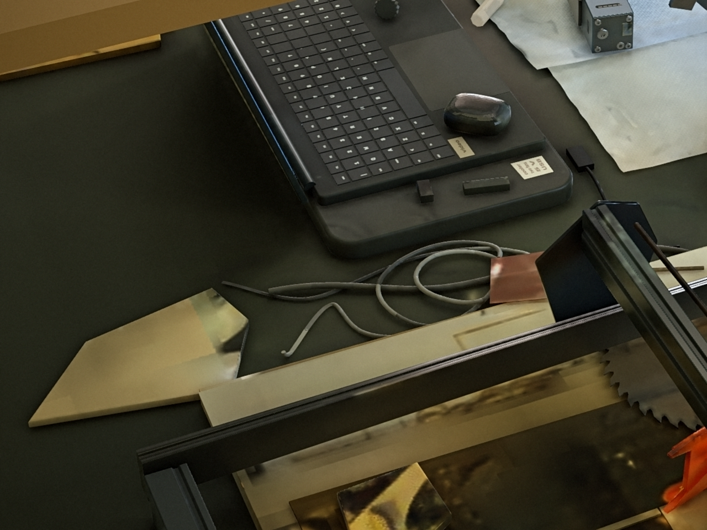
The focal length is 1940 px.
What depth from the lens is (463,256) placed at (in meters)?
1.74

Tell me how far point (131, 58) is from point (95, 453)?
0.58 metres

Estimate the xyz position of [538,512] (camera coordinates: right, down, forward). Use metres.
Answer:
(0.140, 0.186, 1.462)

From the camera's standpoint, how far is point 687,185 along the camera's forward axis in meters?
1.80

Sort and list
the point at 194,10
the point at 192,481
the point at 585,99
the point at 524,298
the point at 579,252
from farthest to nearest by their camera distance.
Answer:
the point at 585,99 > the point at 524,298 > the point at 579,252 > the point at 192,481 > the point at 194,10

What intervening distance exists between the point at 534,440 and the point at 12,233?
1.843 feet

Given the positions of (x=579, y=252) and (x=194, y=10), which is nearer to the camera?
(x=194, y=10)

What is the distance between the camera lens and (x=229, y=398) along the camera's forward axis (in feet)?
5.19

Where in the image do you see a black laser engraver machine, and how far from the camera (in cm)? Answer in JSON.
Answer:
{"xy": [578, 274], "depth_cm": 155.3}

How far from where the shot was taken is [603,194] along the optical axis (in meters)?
1.78

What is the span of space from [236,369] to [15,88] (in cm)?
51.6

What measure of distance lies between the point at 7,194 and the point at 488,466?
1.967ft

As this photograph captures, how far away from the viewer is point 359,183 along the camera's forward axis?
177.3cm

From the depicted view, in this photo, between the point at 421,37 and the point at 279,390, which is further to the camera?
the point at 421,37

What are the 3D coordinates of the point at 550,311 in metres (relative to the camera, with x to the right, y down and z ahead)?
(0.167, 0.040, 1.643)

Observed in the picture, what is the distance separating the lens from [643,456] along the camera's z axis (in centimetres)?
150.1

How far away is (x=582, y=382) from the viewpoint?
1.57 m

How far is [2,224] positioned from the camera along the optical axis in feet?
5.95
